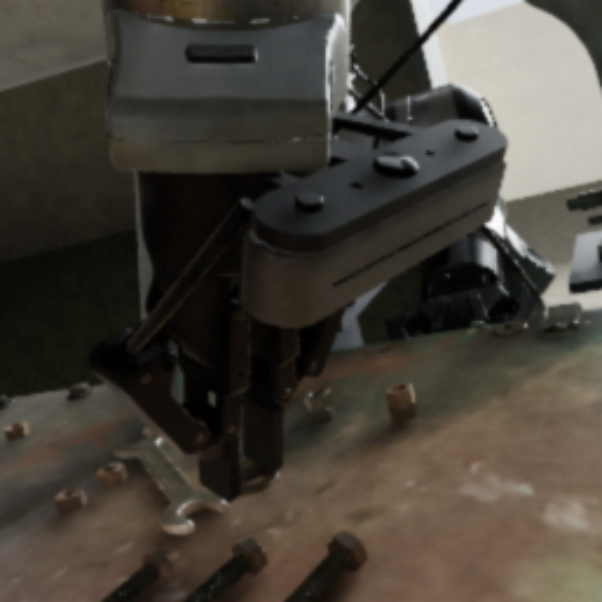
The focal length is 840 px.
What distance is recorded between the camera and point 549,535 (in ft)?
1.048

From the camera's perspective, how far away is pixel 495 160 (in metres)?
0.296

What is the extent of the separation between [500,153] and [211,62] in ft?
0.361

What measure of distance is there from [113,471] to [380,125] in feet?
0.910

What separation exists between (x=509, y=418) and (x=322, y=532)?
0.121 metres

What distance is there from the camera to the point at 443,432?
0.436 metres

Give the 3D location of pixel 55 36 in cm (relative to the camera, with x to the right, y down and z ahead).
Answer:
(-17.8, -19.5, 61.9)

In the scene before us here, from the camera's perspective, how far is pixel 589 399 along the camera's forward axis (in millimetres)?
423

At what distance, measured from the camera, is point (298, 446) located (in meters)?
0.472

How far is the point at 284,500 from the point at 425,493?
73mm

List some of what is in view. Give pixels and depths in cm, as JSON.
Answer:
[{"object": "hex bolt", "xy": [216, 582], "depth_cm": 33.8}, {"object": "wrench", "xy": [190, 502], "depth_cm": 42.7}]

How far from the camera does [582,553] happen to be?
0.302 meters

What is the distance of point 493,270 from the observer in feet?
2.405

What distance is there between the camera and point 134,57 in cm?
25.1

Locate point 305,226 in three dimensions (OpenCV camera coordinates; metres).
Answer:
(0.002, -0.022, 0.238)
